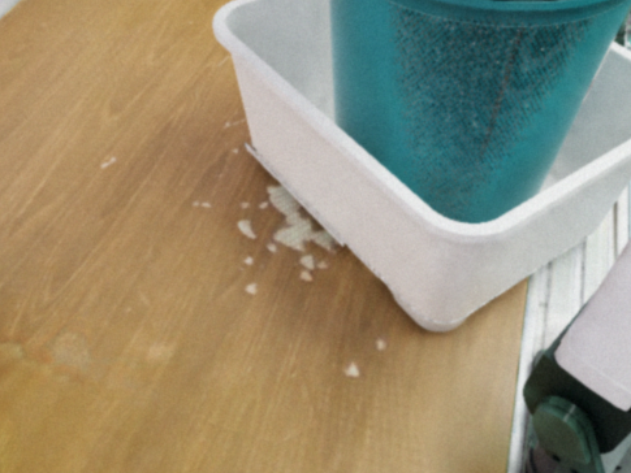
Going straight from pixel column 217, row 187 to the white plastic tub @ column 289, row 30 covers 6.8 inches.
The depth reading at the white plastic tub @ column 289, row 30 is 27.9 inches.
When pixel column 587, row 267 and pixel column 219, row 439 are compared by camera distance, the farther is pixel column 587, row 267.
